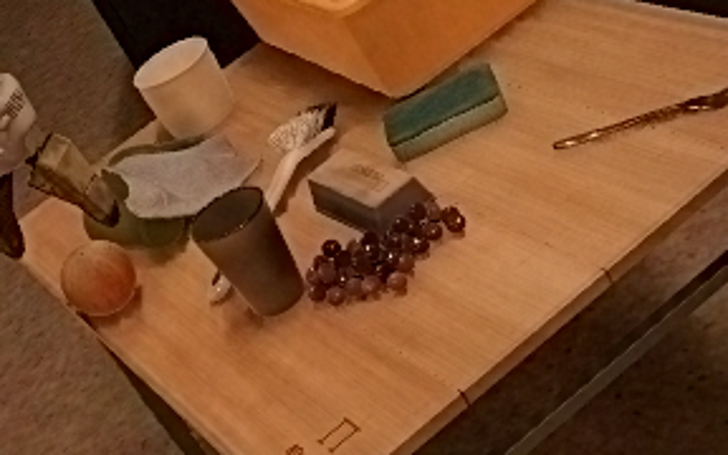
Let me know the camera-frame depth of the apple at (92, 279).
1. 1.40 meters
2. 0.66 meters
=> 1
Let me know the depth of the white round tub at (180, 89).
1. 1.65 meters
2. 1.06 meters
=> 1
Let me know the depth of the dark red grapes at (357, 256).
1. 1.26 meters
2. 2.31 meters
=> 1
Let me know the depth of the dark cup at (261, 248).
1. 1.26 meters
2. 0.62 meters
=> 1
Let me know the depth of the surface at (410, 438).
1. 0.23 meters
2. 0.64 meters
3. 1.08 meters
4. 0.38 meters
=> 3
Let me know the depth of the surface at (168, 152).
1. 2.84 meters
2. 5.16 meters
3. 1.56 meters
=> 3
